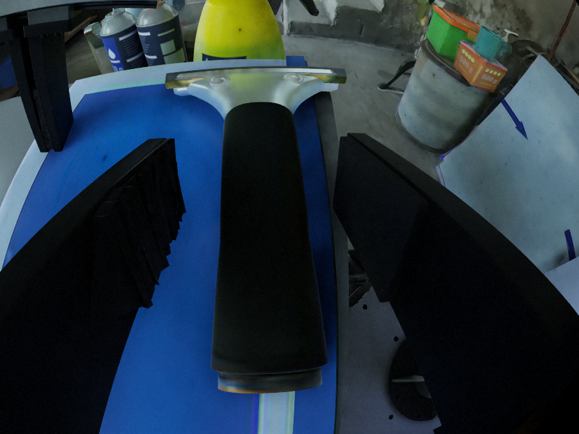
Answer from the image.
I need the approach-axis distance from the fingertips to pixel (13, 55).
A: 35 mm B: 20 mm
B
How should I move — left/right, up/down — so the gripper aims at pixel (25, 210)?
A: 136 mm right; 25 mm up B: 136 mm left; 25 mm up C: 136 mm right; 25 mm down D: 136 mm left; 25 mm down
D
Determine how far the end effector tips are from pixel (328, 105).
A: 91 mm B: 149 mm
A
Along the gripper's pointing direction, how far is the fingertip plane from pixel (25, 210)? [mm]
14 mm
Report the horizontal and vertical correction that brings the gripper in line with pixel (13, 55).
A: 123 mm right; 61 mm down B: 123 mm left; 61 mm up C: 123 mm right; 61 mm up D: 123 mm left; 61 mm down
B
